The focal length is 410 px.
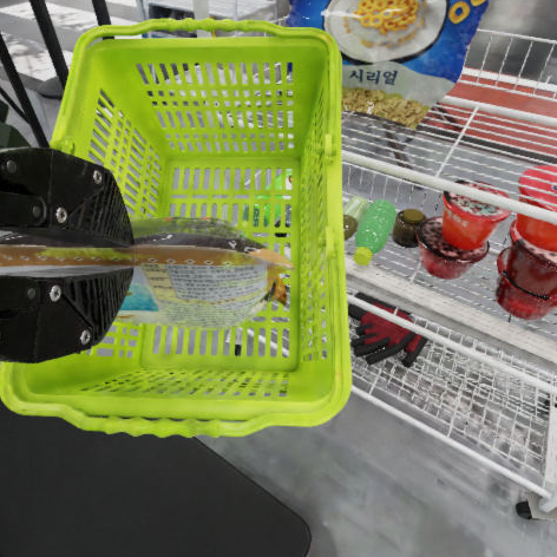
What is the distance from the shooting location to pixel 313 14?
0.51 metres

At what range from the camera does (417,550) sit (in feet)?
2.66

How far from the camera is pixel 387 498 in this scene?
2.837 ft

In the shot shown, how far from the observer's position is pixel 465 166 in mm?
1633

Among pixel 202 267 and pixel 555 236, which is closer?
pixel 202 267

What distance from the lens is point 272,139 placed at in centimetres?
50.9

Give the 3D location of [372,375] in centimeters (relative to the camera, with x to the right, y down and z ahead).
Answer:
(22.7, 22.5, 103.5)

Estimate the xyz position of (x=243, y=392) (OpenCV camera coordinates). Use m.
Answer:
(-0.028, 0.087, 0.340)

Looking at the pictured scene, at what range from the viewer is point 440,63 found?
0.50 meters

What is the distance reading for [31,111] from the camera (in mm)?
1313

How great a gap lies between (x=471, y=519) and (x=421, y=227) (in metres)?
0.56

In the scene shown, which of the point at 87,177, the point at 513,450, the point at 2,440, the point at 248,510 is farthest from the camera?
the point at 513,450

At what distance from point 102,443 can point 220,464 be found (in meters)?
0.18

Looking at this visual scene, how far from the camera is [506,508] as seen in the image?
33.62 inches

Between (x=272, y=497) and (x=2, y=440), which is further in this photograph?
(x=2, y=440)

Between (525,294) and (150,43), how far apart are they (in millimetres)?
611

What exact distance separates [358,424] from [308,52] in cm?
80.2
